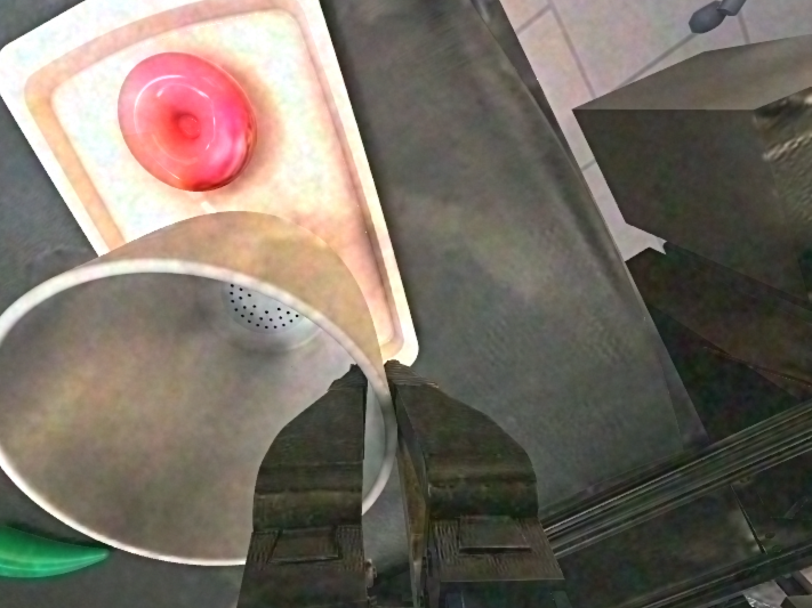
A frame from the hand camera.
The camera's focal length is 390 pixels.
Compute the left/right, up/down and forward/back components of the move to the green pepper, in the hand frame.
(A) left 273mm, then down 213mm, then forward 63mm (B) right 273mm, then down 213mm, then forward 63mm (C) right 273mm, then up 213mm, then forward 63mm (D) left 273mm, then up 213mm, then forward 63mm
-> (A) left 273mm, then down 213mm, then forward 63mm
